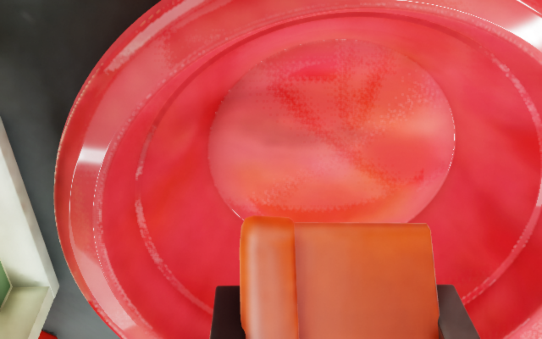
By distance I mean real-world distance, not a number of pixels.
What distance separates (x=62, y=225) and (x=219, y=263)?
0.234 feet

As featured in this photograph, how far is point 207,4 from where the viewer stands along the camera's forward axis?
0.136 metres

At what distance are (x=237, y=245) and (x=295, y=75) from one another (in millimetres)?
74

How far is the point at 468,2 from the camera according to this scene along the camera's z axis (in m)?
0.136

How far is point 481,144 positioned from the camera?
207mm

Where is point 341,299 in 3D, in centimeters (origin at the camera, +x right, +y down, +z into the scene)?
(1.4, 2.6, 11.9)

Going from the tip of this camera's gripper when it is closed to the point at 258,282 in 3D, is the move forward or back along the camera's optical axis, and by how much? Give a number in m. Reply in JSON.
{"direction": "back", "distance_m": 0.020}

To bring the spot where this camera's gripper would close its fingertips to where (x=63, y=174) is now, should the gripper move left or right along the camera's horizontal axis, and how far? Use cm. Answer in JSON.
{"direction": "left", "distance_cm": 7.2}

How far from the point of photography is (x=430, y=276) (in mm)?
121

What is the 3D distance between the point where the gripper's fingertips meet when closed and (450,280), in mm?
103

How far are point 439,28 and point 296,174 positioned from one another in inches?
3.37

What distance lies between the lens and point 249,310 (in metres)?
0.116

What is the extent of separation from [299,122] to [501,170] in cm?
7.3

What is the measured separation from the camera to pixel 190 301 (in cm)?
21.6

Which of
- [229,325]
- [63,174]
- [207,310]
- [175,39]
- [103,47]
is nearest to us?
[229,325]

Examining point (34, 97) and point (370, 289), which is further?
point (34, 97)

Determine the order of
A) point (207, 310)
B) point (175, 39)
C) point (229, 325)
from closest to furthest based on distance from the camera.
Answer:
point (229, 325) → point (175, 39) → point (207, 310)

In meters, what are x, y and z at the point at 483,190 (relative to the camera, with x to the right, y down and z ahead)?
(0.078, 0.008, 0.213)

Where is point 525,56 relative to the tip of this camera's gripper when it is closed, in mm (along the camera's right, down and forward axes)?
(50, -64, 10)

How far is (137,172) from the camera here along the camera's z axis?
0.602 feet

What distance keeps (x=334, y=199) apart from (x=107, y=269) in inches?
3.70

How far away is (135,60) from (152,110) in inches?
0.86

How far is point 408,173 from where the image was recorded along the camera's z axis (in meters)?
0.227

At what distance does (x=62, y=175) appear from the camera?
163 mm

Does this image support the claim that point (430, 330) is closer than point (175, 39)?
Yes

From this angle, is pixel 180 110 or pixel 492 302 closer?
pixel 180 110

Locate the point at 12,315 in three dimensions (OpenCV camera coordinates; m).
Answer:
(-0.105, 0.059, 0.237)
